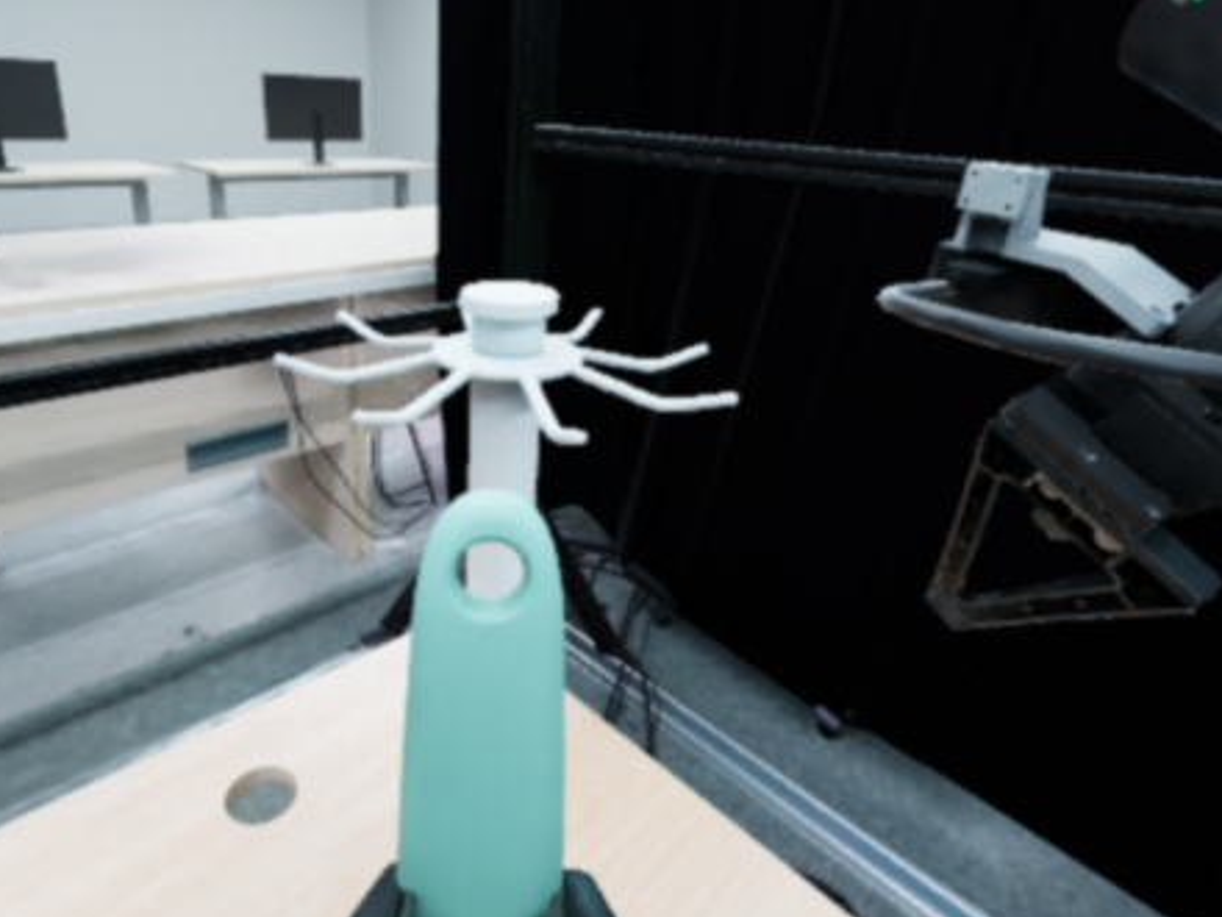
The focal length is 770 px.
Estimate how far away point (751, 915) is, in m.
0.484
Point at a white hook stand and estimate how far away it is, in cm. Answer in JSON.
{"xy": [506, 326], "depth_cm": 18.8}
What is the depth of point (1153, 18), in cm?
23.1
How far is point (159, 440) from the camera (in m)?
1.466
